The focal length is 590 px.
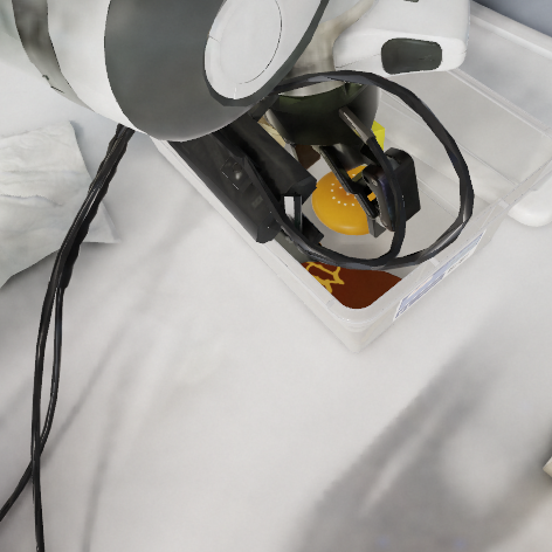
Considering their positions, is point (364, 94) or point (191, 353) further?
point (191, 353)

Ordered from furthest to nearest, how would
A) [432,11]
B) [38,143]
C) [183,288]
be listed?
[38,143] → [183,288] → [432,11]

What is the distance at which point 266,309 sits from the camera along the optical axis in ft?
1.538

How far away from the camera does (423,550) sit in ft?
1.226

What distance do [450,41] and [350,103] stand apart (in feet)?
0.236

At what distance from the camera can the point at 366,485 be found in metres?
0.396

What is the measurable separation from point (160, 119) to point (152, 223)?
0.321 metres

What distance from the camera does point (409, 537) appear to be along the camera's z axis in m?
0.378

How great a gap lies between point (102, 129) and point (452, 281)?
0.372 m

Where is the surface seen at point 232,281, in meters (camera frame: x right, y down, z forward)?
(-0.036, 0.004, 0.485)

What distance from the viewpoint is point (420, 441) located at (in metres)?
0.406

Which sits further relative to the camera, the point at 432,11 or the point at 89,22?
the point at 432,11

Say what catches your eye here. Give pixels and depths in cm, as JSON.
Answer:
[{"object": "crumpled white square", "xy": [0, 221], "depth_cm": 53.6}]

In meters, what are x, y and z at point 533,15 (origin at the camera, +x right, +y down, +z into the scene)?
(0.258, -0.260, 0.568)

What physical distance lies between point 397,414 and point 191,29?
0.313 meters

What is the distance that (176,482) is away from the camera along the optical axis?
411mm

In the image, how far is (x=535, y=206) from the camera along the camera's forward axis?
0.470 m

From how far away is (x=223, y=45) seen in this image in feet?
0.648
